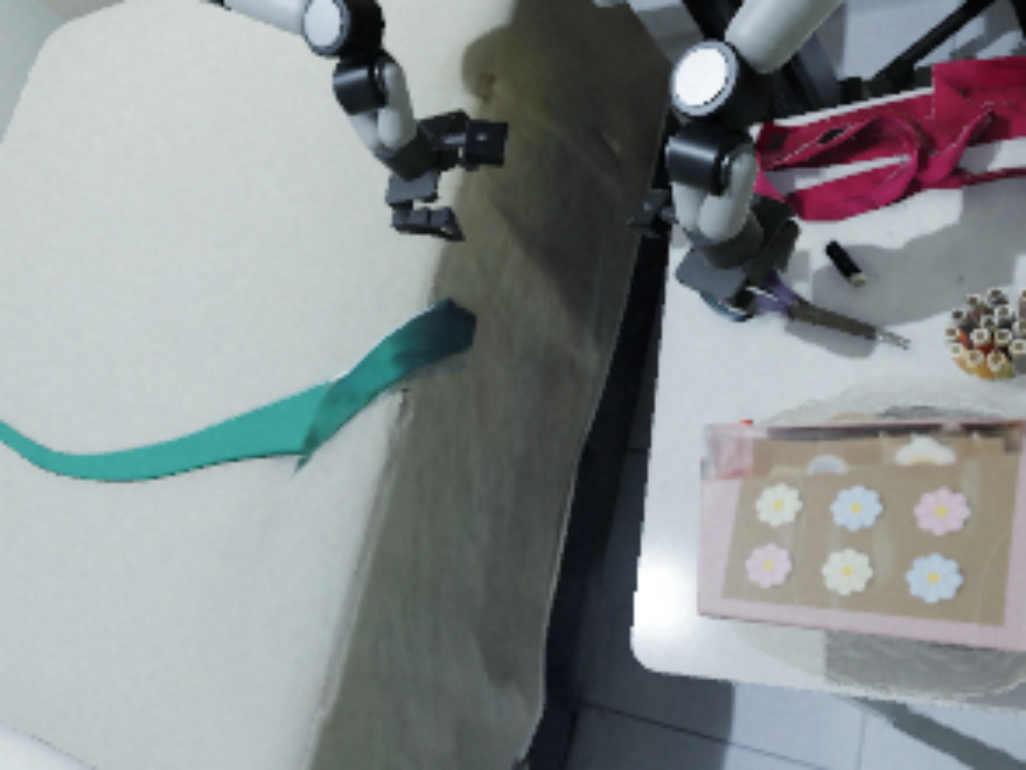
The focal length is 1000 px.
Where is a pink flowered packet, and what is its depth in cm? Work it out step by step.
Position in the image: (859, 565)
Opposite edges: (880, 420), (880, 637)
Size in the image = 637 - 420 = 217 px
Actual size ≈ 16.6 cm
Distance = focal length × actual size / size in the image = 1000 × 16.6 / 217 = 76.5 cm
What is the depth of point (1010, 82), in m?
0.946
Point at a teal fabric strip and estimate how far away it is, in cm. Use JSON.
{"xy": [295, 414], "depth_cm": 133.2}
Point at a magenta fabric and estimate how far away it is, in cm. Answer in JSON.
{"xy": [1003, 85], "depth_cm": 95.1}
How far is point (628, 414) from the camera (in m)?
1.876
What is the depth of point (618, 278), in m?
1.682
